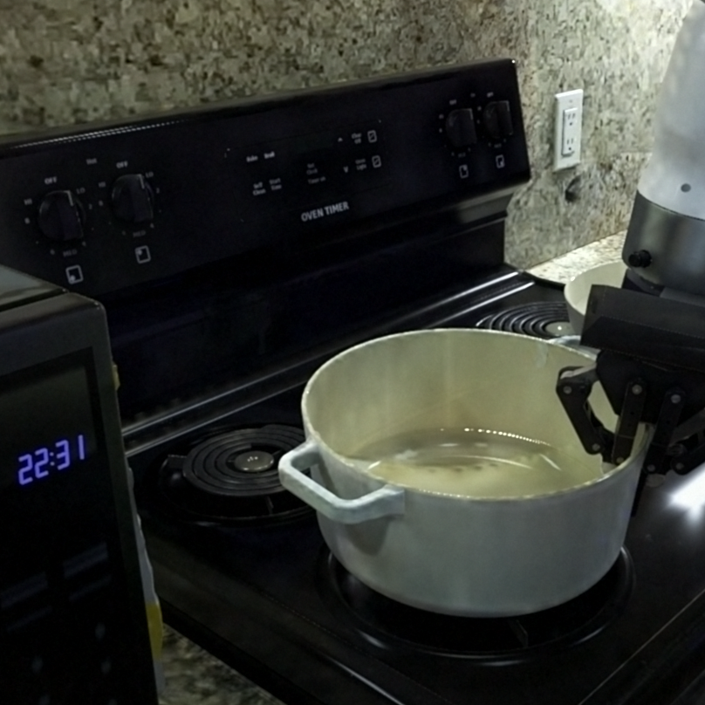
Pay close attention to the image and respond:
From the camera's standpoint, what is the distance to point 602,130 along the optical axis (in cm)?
171.3

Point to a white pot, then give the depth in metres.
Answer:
[433,448], 0.849 metres

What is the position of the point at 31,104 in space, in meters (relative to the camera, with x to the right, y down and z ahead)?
(-0.299, -0.232, 1.000)

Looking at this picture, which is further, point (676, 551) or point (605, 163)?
point (605, 163)

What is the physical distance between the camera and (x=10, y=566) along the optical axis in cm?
49.1

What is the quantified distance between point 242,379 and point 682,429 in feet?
1.473

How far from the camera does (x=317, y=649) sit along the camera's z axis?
0.704 meters

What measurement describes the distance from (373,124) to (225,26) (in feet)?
0.619

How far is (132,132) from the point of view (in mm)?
974

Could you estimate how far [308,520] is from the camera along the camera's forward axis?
86.7cm

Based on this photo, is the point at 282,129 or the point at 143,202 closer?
the point at 143,202

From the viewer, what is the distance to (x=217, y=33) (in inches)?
44.49

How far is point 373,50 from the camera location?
1.300 meters

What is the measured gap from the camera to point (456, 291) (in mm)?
1345

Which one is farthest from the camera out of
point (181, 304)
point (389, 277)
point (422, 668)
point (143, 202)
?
point (389, 277)

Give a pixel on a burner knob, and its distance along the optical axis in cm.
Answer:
(63, 225), 91.8 cm

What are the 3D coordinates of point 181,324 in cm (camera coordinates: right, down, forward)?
(-17.4, -2.9, 107.4)

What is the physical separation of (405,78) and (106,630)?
2.757 feet

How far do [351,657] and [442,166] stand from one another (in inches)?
28.42
